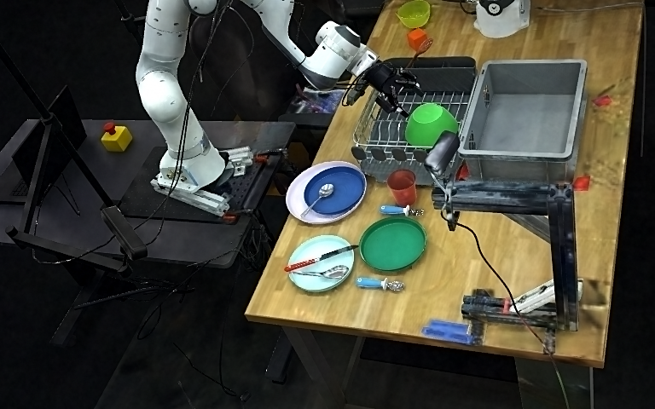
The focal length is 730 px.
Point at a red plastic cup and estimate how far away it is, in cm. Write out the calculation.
Location: (404, 185)
Opposite edges: (400, 169), (402, 206)
Span in the image = √((402 − 400)² + (206 − 169)²) = 37 px
True span ≈ 10.4 cm
Distance = focal length × true span ÷ span in the image = 730 × 10.4 ÷ 37 = 205.2 cm
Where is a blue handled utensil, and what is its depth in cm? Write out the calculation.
Location: (374, 284)
Opposite edges: (356, 284), (404, 284)
Span in the image = 404 − 356 = 48 px
True span ≈ 12.4 cm
Distance = focal length × true span ÷ span in the image = 730 × 12.4 ÷ 48 = 188.6 cm
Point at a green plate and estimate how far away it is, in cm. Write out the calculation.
Location: (386, 245)
Opposite edges: (359, 244), (426, 244)
Span in the image = 426 − 359 = 67 px
True span ≈ 18.1 cm
Distance = focal length × true span ÷ span in the image = 730 × 18.1 ÷ 67 = 197.2 cm
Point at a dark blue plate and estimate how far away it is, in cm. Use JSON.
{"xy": [354, 187], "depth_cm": 214.3}
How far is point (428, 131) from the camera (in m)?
2.077
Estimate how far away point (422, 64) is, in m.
2.247
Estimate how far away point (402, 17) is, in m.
2.641
